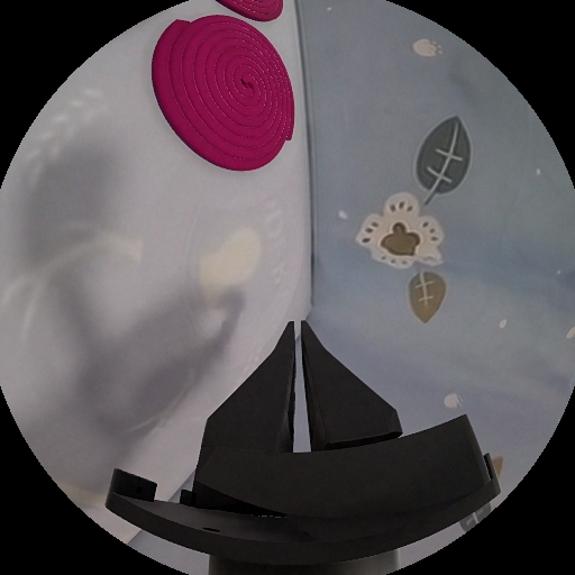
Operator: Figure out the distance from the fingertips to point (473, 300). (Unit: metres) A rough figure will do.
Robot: Around 0.21 metres.
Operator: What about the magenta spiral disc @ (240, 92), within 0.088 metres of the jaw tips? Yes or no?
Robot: No.
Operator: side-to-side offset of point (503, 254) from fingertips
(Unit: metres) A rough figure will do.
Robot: 0.20 metres right.
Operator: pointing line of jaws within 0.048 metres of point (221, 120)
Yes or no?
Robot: No.
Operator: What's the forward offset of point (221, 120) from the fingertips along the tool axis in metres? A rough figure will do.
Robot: Around 0.03 metres.
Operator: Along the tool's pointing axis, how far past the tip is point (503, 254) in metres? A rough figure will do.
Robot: Around 0.04 metres.
